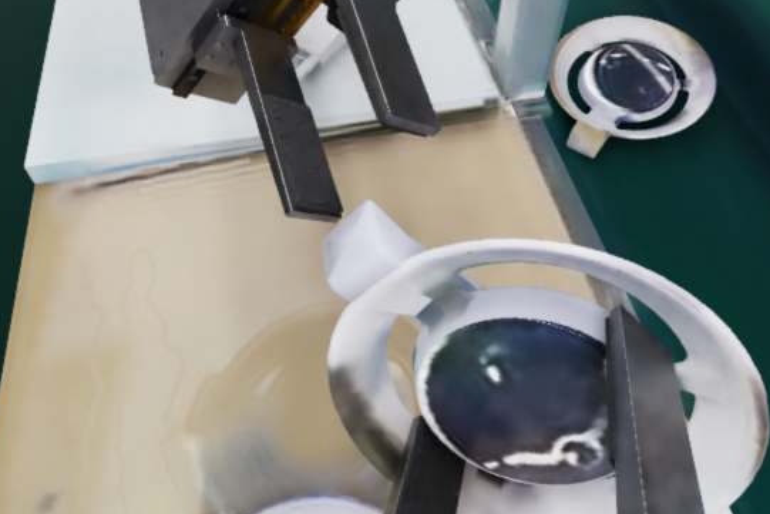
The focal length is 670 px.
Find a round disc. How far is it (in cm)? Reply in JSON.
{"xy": [645, 71], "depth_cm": 57.1}
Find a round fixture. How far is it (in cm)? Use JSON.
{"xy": [507, 356], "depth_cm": 20.7}
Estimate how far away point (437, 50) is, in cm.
58.7
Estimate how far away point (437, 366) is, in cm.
21.8
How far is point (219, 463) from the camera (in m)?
0.386
